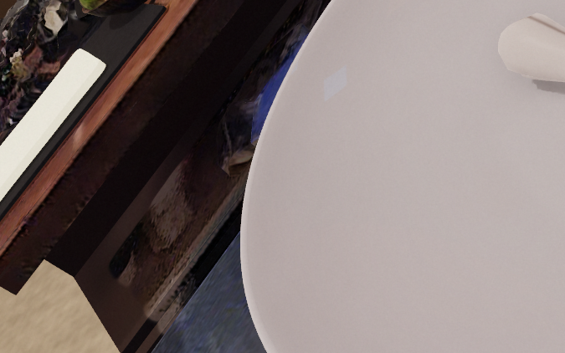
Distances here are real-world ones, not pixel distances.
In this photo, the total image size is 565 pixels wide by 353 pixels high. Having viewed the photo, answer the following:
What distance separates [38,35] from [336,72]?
4.552 feet

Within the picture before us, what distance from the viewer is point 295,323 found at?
0.308m

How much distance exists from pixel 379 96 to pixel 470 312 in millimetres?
134

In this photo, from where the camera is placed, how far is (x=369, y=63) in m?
0.402

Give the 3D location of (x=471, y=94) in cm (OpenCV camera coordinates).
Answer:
(8.1, -3.5, 36.5)

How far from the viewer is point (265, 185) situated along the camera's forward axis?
370mm

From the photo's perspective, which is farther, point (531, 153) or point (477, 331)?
point (531, 153)

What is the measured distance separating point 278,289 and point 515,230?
0.091 metres

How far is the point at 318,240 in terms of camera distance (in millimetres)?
347

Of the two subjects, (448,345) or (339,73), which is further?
(339,73)

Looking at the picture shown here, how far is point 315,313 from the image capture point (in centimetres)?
31.3

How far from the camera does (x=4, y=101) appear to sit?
1.675 m

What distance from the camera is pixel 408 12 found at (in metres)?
0.406

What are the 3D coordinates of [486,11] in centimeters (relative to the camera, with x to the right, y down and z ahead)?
(9.3, -7.5, 38.5)

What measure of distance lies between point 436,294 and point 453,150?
0.240 ft

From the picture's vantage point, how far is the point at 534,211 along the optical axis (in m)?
0.302

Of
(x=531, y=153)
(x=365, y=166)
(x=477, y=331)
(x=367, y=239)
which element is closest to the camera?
(x=477, y=331)

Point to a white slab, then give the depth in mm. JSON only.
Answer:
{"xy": [0, 163], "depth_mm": 1496}
